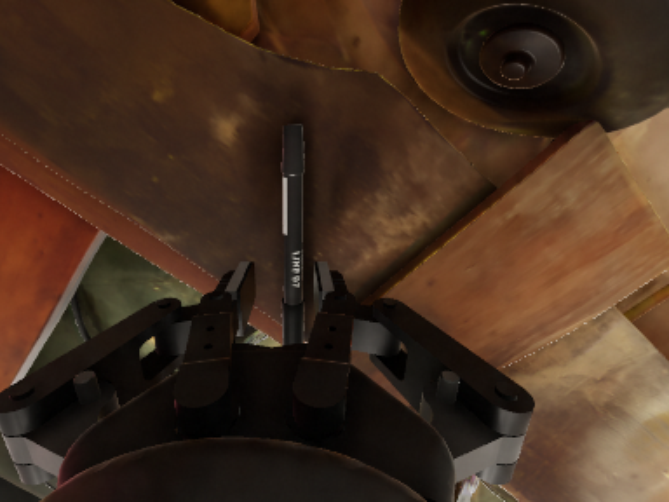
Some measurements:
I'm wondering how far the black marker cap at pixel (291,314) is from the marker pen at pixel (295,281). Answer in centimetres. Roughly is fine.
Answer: 2
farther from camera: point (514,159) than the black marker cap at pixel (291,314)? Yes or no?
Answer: yes
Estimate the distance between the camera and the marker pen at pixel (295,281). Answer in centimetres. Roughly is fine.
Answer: 17
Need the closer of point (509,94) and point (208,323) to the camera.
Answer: point (208,323)
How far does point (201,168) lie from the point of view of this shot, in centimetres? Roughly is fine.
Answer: 16
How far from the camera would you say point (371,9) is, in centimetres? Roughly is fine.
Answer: 18
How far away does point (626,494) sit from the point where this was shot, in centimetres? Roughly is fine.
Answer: 27
